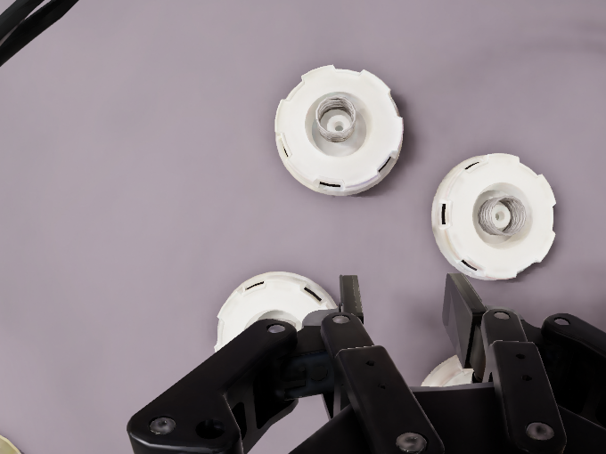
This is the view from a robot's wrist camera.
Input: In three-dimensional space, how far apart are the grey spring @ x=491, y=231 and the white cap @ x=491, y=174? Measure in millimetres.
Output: 28
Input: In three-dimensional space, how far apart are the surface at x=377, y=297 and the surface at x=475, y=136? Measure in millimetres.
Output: 99
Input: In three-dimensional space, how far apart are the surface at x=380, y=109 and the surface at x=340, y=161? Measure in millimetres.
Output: 32
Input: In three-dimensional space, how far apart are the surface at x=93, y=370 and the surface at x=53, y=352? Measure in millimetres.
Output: 31
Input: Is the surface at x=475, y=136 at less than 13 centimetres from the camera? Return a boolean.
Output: False
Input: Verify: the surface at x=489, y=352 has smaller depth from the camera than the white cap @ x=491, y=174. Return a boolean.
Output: True
